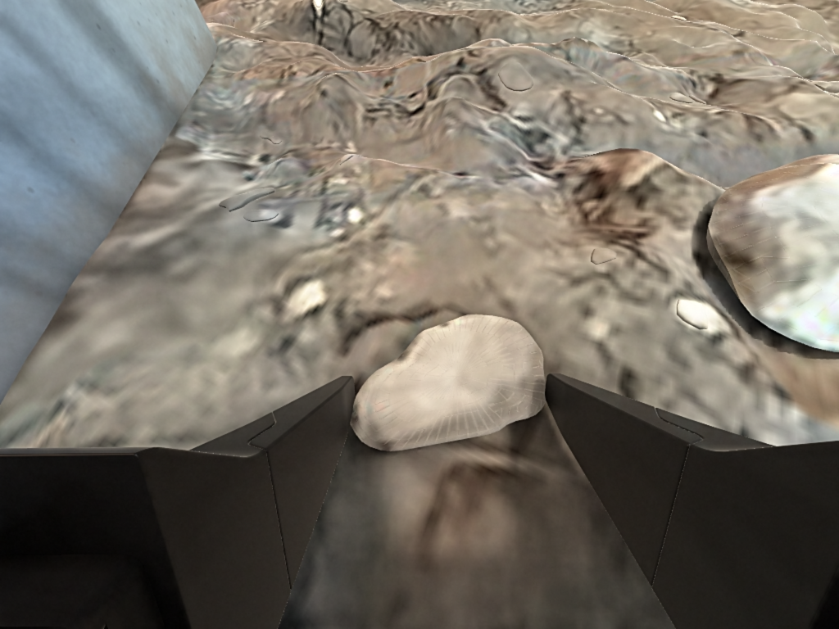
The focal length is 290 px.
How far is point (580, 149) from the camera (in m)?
0.216
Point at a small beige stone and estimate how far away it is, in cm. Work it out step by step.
Position in the image: (455, 362)
Edge pixels: (355, 397), (543, 362)
Apparent size = sqrt((543 - 355)**2 + (397 - 362)**2) = 191 px
Actual size ~ 7.4 cm
Distance = focal length * actual size / apparent size = 290 * 7.4 / 191 = 11.2 cm
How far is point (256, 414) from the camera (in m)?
0.114
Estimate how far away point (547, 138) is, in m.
0.219
